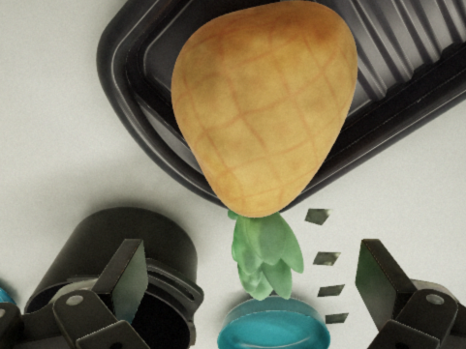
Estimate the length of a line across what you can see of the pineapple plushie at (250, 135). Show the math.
True size ≈ 7.3 cm
Endpoints: (174, 114), (326, 157)
Size in pixels = √((326 - 174)² + (157 - 114)²) = 158 px
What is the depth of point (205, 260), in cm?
33.0
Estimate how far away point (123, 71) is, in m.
0.197
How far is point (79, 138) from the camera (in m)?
0.251
